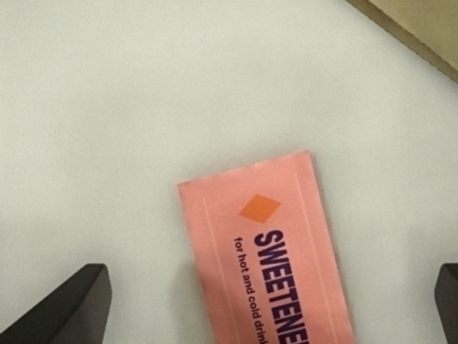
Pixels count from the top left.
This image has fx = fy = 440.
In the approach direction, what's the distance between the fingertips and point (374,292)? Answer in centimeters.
1.3 centimeters forward.
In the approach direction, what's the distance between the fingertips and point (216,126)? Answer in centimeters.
3.6 centimeters forward.
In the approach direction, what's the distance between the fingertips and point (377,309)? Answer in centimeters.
1.0 centimeters forward.
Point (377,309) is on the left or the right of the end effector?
Right, no doubt.
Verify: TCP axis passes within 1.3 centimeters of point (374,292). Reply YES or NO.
NO
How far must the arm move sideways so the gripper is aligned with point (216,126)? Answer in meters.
Looks like 0.015 meters to the left.
